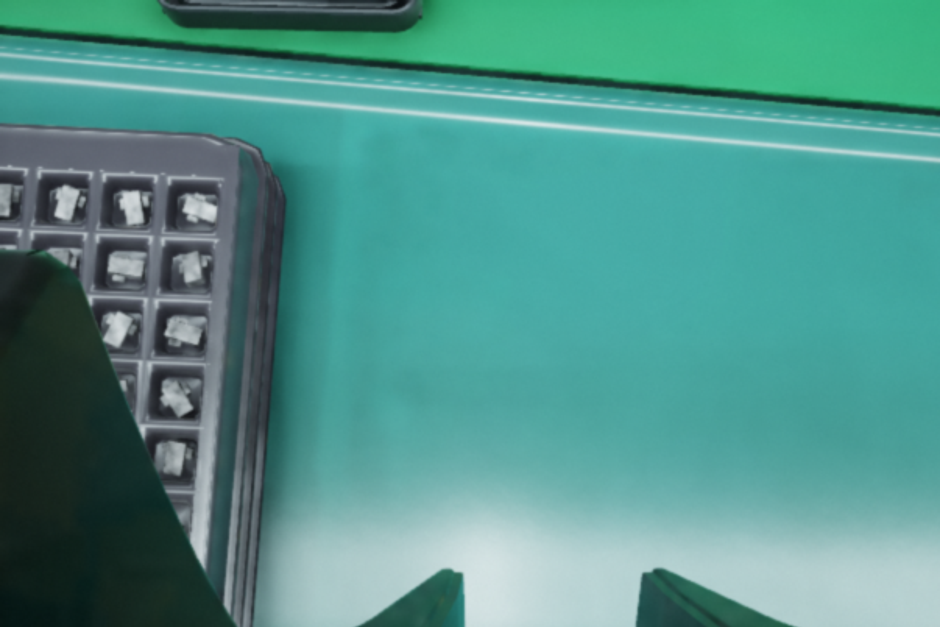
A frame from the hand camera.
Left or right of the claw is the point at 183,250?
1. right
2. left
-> 2
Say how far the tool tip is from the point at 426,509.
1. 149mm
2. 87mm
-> 1
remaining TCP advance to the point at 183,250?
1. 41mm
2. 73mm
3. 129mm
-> 3
